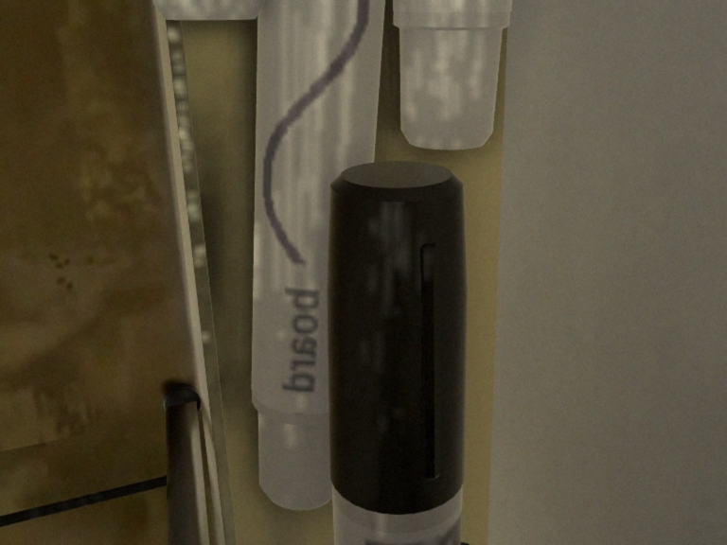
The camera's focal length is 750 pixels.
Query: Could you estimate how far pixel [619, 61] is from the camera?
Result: 0.103 m.
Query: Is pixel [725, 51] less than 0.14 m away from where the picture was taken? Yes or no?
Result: Yes.
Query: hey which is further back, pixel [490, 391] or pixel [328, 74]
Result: Pixel [490, 391].
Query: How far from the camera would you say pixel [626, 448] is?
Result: 0.114 m.
